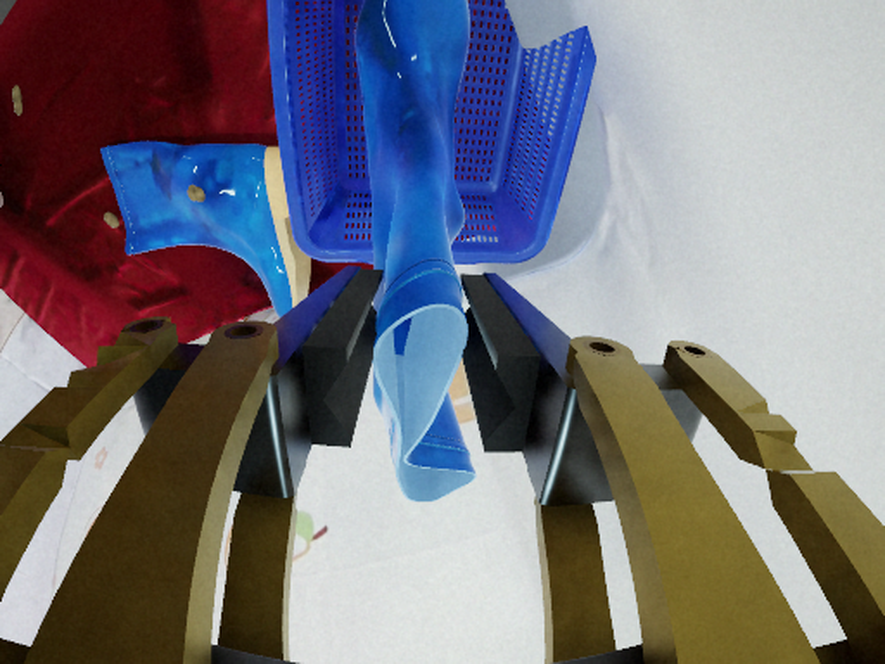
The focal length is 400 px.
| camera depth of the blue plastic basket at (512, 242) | 42.6 cm. |
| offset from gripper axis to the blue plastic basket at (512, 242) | Right by 10.0 cm, down by 1.8 cm. |
